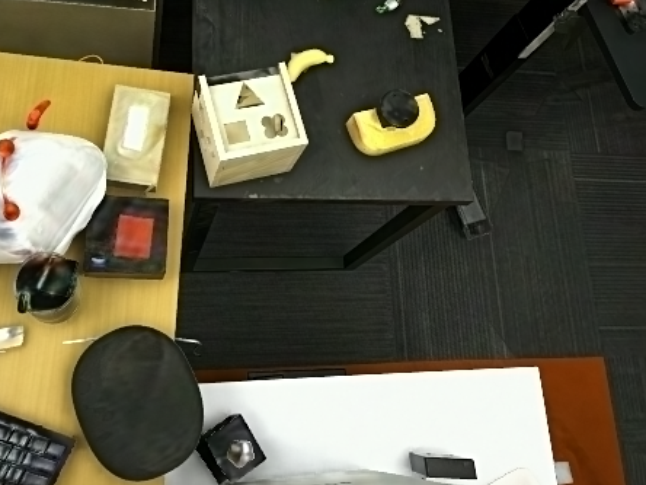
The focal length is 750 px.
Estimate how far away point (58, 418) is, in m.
1.049
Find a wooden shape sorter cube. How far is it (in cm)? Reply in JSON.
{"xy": [221, 123], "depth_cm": 113.3}
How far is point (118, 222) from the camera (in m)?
1.105
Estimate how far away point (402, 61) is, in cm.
138.9
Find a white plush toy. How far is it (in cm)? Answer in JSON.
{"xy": [16, 203], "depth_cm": 94.3}
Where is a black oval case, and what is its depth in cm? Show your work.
Pixel: (121, 415)
Edge pixels: (108, 332), (168, 473)
Apparent span = sqrt((168 - 108)^2 + (473 - 332)^2) = 153 px
Real span ≈ 20.6 cm
Depth = focal length * real span / apparent span = 750 * 20.6 / 153 = 101.0 cm
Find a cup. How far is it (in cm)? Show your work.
Pixel: (54, 296)
Edge pixels: (13, 288), (81, 288)
Apparent span = 81 - 13 = 68 px
Real span ≈ 8.7 cm
Depth = focal length * real span / apparent span = 750 * 8.7 / 68 = 96.0 cm
